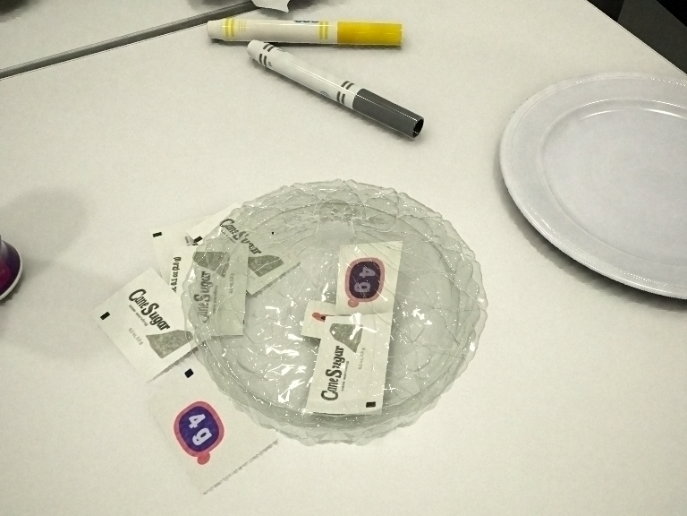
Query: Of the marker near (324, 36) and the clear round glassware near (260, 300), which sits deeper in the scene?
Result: marker
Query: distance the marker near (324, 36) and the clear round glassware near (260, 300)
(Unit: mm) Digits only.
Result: 282
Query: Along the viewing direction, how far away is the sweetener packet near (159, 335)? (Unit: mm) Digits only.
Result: 350
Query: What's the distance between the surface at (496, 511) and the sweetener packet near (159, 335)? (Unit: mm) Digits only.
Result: 177
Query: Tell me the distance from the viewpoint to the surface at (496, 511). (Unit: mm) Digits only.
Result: 302
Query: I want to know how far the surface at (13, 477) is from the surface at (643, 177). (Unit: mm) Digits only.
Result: 374
